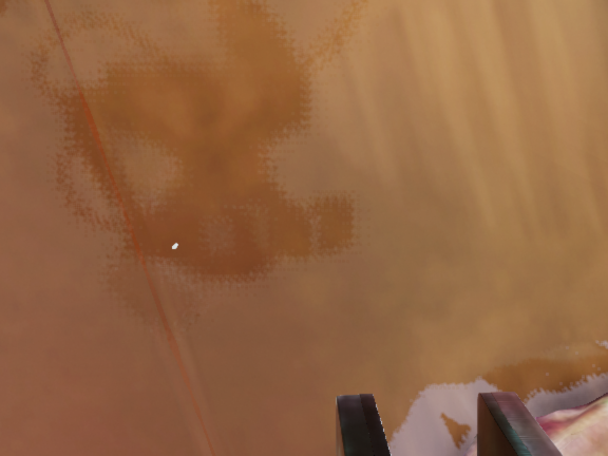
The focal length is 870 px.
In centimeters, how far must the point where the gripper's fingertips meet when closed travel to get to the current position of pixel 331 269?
13.0

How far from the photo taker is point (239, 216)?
287 millimetres

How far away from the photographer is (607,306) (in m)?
0.31

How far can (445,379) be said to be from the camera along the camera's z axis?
0.30m

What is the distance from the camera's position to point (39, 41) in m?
0.27

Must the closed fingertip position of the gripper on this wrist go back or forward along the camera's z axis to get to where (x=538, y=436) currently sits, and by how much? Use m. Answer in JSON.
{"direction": "back", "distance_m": 0.022}

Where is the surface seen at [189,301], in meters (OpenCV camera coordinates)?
(-0.038, 0.024, 0.288)

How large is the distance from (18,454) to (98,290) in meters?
0.06

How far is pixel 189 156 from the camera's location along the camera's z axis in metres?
0.28

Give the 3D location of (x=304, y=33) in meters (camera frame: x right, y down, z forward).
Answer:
(0.000, -0.063, 0.281)

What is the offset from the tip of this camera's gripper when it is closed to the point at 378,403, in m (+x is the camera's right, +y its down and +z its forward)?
(0.003, 0.020, 0.135)

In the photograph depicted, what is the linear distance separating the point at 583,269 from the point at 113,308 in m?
0.16

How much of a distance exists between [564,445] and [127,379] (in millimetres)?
142

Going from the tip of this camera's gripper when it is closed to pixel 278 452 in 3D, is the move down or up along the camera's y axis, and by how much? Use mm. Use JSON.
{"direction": "down", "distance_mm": 36}

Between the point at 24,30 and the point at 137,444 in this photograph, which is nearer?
the point at 24,30

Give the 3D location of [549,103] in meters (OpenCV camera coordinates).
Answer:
(0.083, -0.042, 0.296)

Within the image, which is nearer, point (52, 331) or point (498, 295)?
point (52, 331)

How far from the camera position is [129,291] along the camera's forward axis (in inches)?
11.23

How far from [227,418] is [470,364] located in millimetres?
86

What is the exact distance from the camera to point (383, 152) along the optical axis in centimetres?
29.1

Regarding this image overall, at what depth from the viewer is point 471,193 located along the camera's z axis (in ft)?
0.97

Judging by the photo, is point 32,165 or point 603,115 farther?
point 603,115

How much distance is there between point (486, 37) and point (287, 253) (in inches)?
3.83

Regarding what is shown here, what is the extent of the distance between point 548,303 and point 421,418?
0.06 meters

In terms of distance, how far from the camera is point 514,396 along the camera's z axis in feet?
0.53
